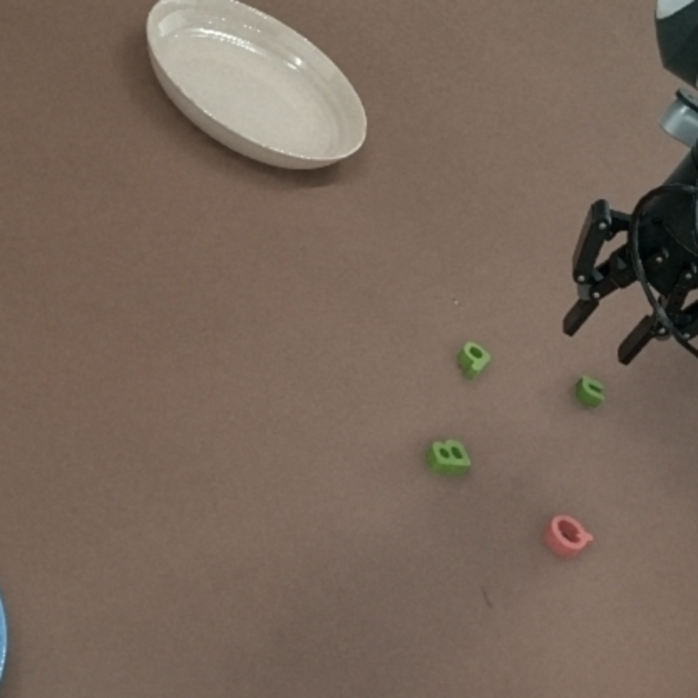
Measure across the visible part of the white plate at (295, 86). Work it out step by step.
Actual size: about 19.8 cm
Opposite edges: (149, 14), (354, 151)
Apparent size = sqrt((354 - 149)^2 + (151 - 14)^2) = 247 px
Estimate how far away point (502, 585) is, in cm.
100.6
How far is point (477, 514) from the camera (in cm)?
103.7
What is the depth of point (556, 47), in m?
1.630
